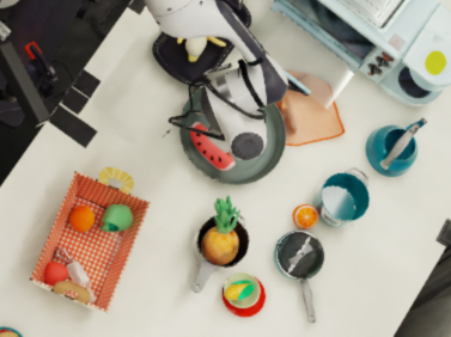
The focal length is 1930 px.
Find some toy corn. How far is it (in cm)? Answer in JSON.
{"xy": [237, 288], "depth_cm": 425.8}
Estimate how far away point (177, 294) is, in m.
4.291
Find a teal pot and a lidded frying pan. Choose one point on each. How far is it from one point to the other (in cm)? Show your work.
Teal pot: at (346, 195), depth ≈ 444.2 cm
Lidded frying pan: at (297, 247), depth ≈ 433.9 cm
Gap across the image ≈ 16.4 cm
Depth gap = 444.2 - 433.9 = 10.3 cm
Total distance = √(gap across the image² + depth gap²) = √(16.4² + 10.3²) = 19.4 cm
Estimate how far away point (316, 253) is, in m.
4.345
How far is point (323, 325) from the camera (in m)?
4.334
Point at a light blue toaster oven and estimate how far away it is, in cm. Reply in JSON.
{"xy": [404, 67], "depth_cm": 452.7}
